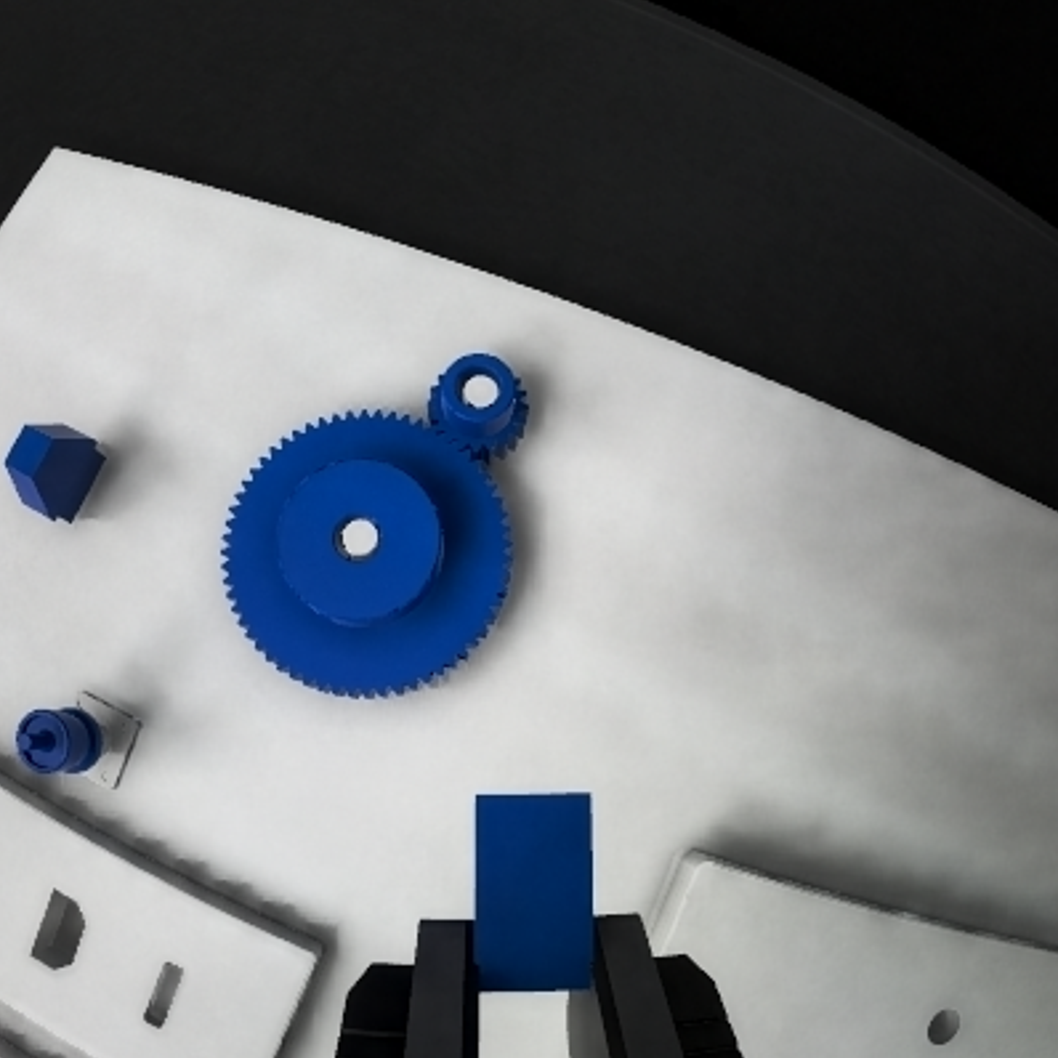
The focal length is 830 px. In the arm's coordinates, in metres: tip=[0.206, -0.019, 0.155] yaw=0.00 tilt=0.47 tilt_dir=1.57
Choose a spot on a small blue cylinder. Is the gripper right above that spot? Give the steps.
Small blue cylinder: at (67, 732)
Going straight down, the gripper lands at: (498, 876)
Error right in the picture ~ -0.086 m
Error up in the picture ~ 0.029 m
Picture right, in the arm's axes = (cos(yaw), sin(yaw)) = (cos(0.00), sin(0.00)) = (1.000, 0.000)
Picture up, in the arm's axes = (-sin(yaw), cos(yaw)) = (0.000, 1.000)
Move = error right * picture right + error up * picture up = -0.086 * (1.000, 0.000) + 0.029 * (0.000, 1.000) = (-0.086, 0.029) m
New position = tip + move = (0.206, -0.019) + (-0.086, 0.029) = (0.120, 0.010) m
Length of the move = sqrt((-0.086)**2 + 0.029**2) = 0.091 m
Lined up (within 0.02 m)? 0.091 >= 0.02, so no
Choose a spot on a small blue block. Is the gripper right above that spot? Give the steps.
Small blue block: at (59, 458)
Going straight down, the gripper lands at: (498, 876)
Error right in the picture ~ -0.097 m
Error up in the picture ~ 0.087 m
Picture right, in the arm's axes = (cos(yaw), sin(yaw)) = (cos(0.00), sin(0.00)) = (1.000, 0.000)
Picture up, in the arm's axes = (-sin(yaw), cos(yaw)) = (0.000, 1.000)
Move = error right * picture right + error up * picture up = -0.097 * (1.000, 0.000) + 0.087 * (0.000, 1.000) = (-0.097, 0.087) m
New position = tip + move = (0.206, -0.019) + (-0.097, 0.087) = (0.109, 0.068) m
Length of the move = sqrt((-0.097)**2 + 0.087**2) = 0.130 m
Lined up (within 0.02 m)? 0.130 >= 0.02, so no
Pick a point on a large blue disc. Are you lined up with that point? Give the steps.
Large blue disc: at (330, 479)
Going straight down, the gripper lands at: (498, 876)
Error right in the picture ~ -0.035 m
Error up in the picture ~ 0.082 m
Picture right, in the arm's axes = (cos(yaw), sin(yaw)) = (cos(0.00), sin(0.00)) = (1.000, 0.000)
Picture up, in the arm's axes = (-sin(yaw), cos(yaw)) = (0.000, 1.000)
Move = error right * picture right + error up * picture up = -0.035 * (1.000, 0.000) + 0.082 * (0.000, 1.000) = (-0.035, 0.082) m
New position = tip + move = (0.206, -0.019) + (-0.035, 0.082) = (0.171, 0.063) m
Length of the move = sqrt((-0.035)**2 + 0.082**2) = 0.089 m
Lined up (within 0.02 m)? 0.089 >= 0.02, so no
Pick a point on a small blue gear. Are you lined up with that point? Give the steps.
Small blue gear: at (479, 423)
Going straight down, the gripper lands at: (498, 876)
Error right in the picture ~ -0.005 m
Error up in the picture ~ 0.094 m
Picture right, in the arm's axes = (cos(yaw), sin(yaw)) = (cos(0.00), sin(0.00)) = (1.000, 0.000)
Picture up, in the arm's axes = (-sin(yaw), cos(yaw)) = (0.000, 1.000)
Move = error right * picture right + error up * picture up = -0.005 * (1.000, 0.000) + 0.094 * (0.000, 1.000) = (-0.005, 0.094) m
New position = tip + move = (0.206, -0.019) + (-0.005, 0.094) = (0.201, 0.075) m
Length of the move = sqrt((-0.005)**2 + 0.094**2) = 0.094 m
Lined up (within 0.02 m)? 0.094 >= 0.02, so no
